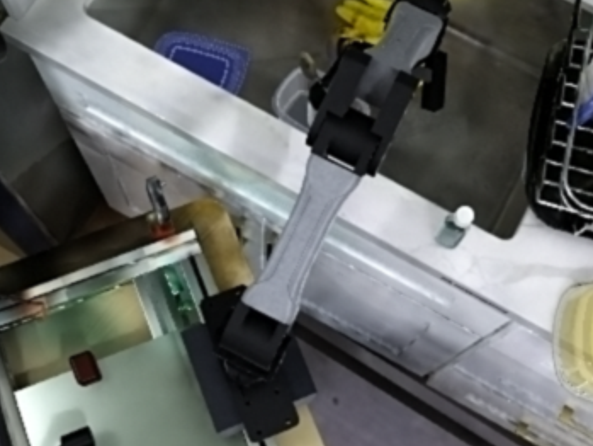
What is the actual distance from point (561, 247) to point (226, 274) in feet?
1.672

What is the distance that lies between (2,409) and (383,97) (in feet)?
2.351

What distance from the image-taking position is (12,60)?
1417 millimetres

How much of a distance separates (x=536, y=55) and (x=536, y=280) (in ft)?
1.604

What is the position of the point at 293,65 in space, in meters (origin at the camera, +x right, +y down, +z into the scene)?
(-0.006, -0.277, 1.549)

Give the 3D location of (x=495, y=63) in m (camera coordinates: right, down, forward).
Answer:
(0.354, -0.283, 1.560)

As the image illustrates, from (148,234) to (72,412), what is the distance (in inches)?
11.44

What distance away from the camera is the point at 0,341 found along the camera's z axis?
1323mm

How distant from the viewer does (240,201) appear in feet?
4.789

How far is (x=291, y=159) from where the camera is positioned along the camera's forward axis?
4.082 ft

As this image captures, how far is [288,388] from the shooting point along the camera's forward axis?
115.2cm

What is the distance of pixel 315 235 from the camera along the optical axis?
101.9 centimetres

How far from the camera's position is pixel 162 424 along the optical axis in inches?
50.31

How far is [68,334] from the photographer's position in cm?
134.7

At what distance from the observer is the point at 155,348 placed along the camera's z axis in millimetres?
1309

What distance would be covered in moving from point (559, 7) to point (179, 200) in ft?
2.484

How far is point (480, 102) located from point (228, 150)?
0.524m

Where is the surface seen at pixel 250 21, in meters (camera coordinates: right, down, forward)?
(-0.082, -0.359, 1.567)
